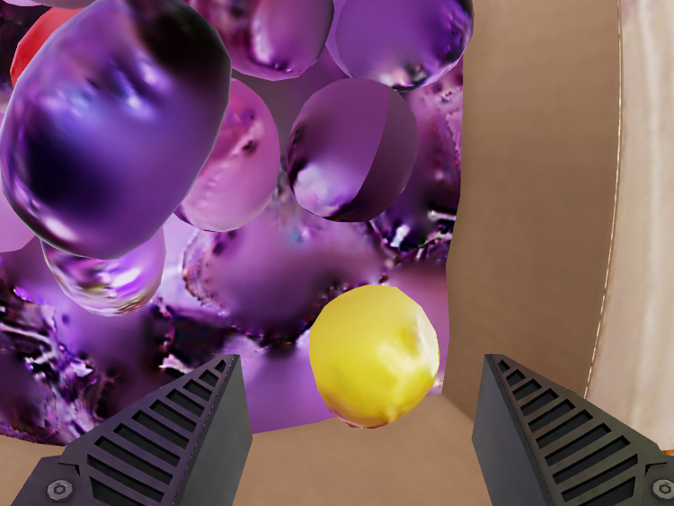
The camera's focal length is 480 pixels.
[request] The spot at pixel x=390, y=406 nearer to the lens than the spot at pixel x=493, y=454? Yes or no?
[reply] no
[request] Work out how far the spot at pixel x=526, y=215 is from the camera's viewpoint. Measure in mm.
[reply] approximately 130 millimetres
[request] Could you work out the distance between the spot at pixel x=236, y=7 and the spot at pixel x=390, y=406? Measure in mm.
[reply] approximately 111 millimetres
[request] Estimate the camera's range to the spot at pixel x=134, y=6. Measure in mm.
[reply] approximately 70 millimetres
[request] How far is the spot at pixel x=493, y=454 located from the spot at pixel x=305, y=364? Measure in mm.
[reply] approximately 82 millimetres
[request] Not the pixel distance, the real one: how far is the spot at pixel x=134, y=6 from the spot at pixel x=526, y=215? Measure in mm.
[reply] approximately 113 millimetres
